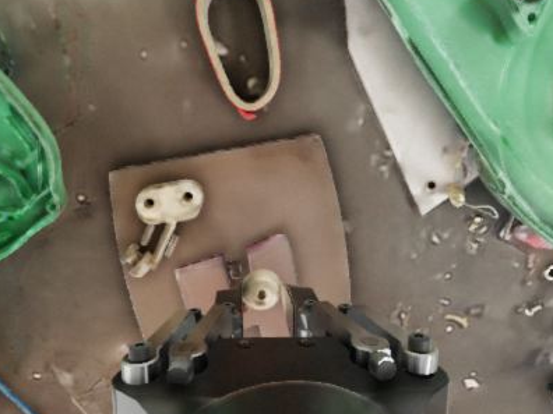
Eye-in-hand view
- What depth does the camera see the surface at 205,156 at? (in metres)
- 0.251 m
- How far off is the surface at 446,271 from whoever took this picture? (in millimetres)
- 291 mm
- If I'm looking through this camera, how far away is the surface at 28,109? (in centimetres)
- 18.7 cm
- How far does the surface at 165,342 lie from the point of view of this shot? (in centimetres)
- 12.5 cm
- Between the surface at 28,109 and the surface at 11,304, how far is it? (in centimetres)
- 15.1 cm
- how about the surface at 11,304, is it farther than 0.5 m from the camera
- No
